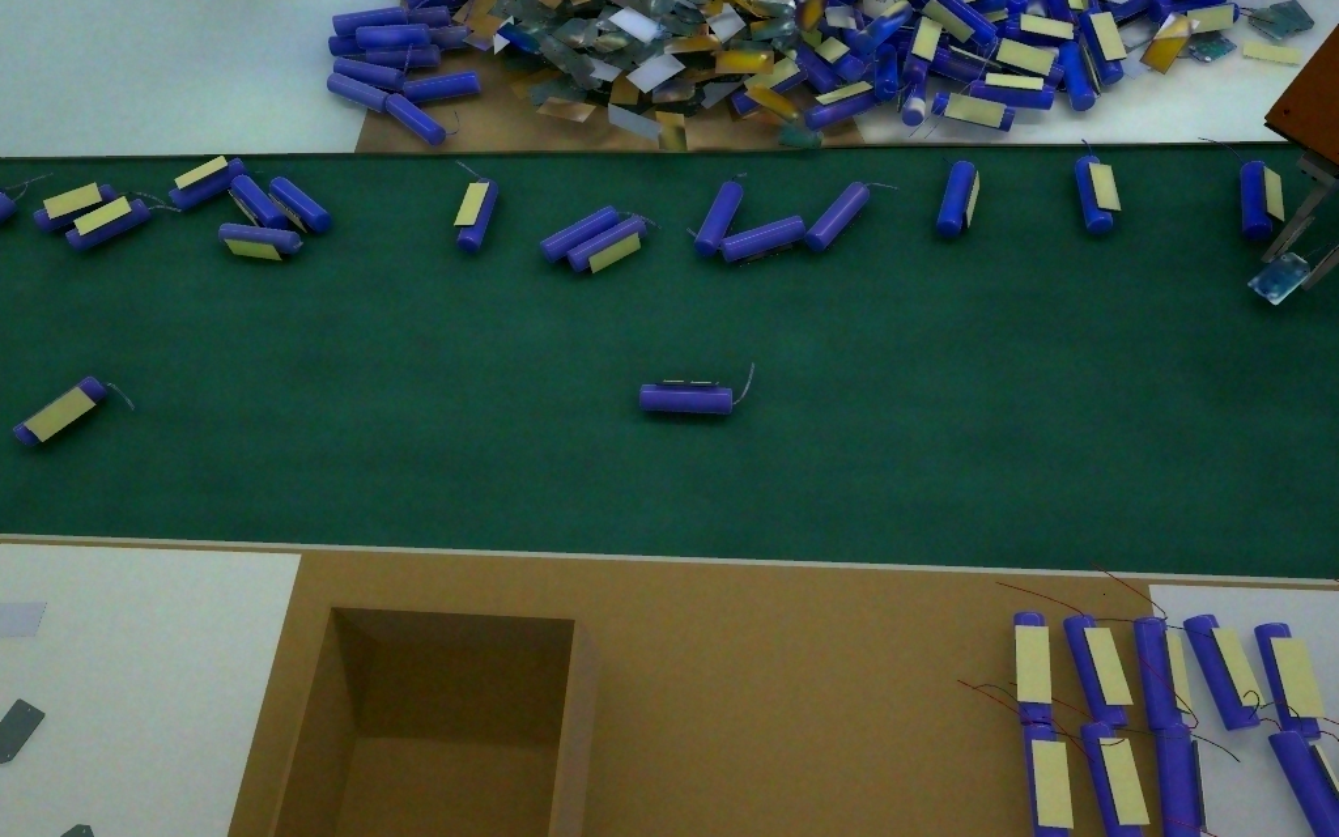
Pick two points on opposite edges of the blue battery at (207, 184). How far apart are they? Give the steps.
Physical size: about 6.6 cm
Opposite edges: (173, 202), (244, 166)
Apparent size = sqrt((244 - 173)^2 + (202 - 166)^2) = 80 px
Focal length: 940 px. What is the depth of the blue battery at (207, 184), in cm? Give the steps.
Distance from the camera = focal length * physical size / apparent size = 940 * 6.6 / 80 = 77.5 cm
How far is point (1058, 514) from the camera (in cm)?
62.8
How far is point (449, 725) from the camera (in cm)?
58.5
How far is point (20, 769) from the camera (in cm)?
59.6
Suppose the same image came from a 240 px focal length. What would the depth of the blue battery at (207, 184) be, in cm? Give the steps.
Distance from the camera = focal length * physical size / apparent size = 240 * 6.6 / 80 = 19.8 cm
